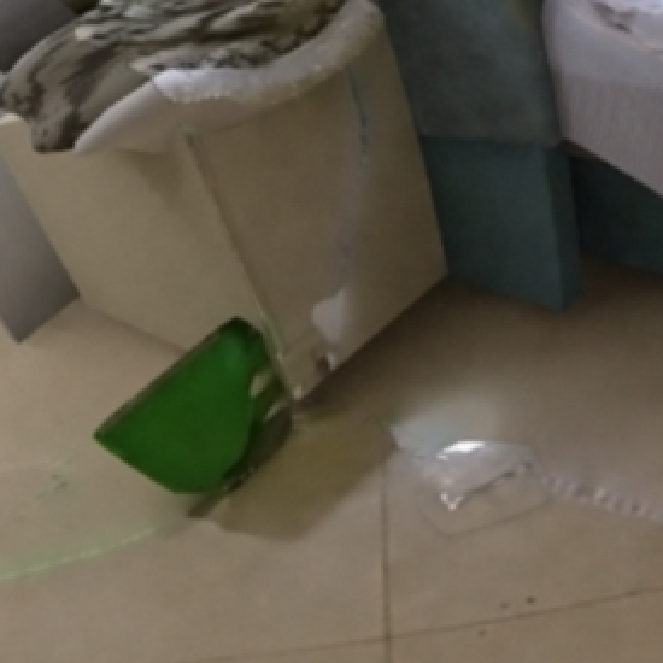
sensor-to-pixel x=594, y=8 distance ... 31 inches
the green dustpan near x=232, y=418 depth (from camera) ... 40 inches
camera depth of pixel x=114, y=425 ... 34 inches
